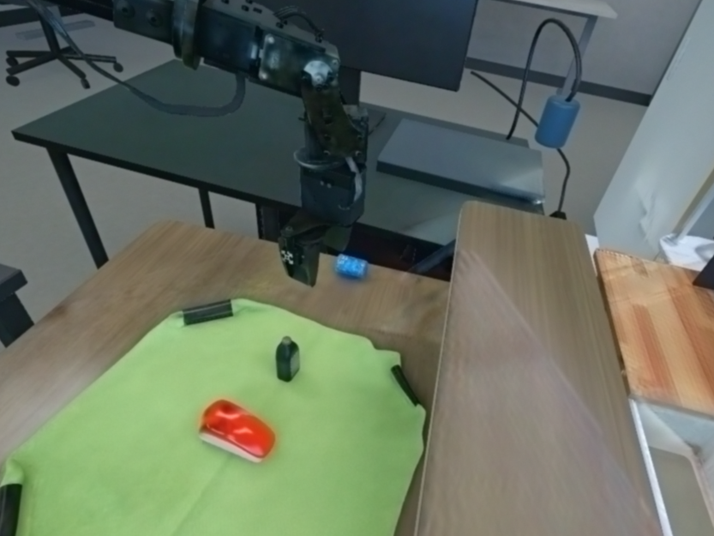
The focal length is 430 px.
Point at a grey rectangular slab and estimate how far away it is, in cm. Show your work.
Pixel: (455, 169)
Edges: (386, 143), (544, 182)
Size in pixels = √((544 - 386)² + (182 - 143)²) = 163 px
Real size ≈ 36.0 cm
Depth = focal length · real size / size in pixels = 430 · 36.0 / 163 = 95.0 cm
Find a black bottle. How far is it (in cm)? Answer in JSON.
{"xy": [286, 367], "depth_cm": 38.4}
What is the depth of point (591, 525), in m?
0.216
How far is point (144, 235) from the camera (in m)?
0.535
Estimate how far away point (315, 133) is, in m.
0.295
